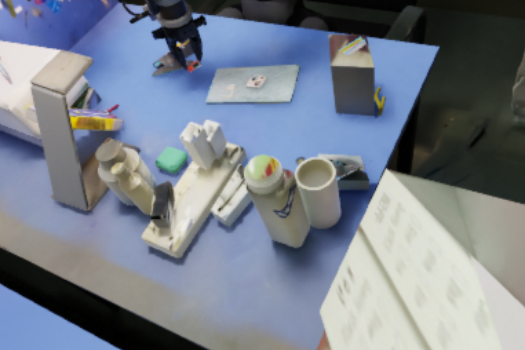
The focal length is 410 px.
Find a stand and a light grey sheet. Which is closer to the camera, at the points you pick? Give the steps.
Stand: pixel (75, 185), depth ≈ 68.8 cm
Light grey sheet: pixel (283, 81), depth ≈ 80.2 cm
Compare the depths: 68.8 < 80.2
Answer: stand
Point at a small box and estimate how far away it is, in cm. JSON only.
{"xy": [360, 91], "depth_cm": 68.6}
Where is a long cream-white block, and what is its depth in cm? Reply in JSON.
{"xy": [197, 194], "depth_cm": 66.5}
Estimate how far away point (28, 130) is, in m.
0.75
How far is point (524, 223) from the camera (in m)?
0.46
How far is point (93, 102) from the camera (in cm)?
84.9
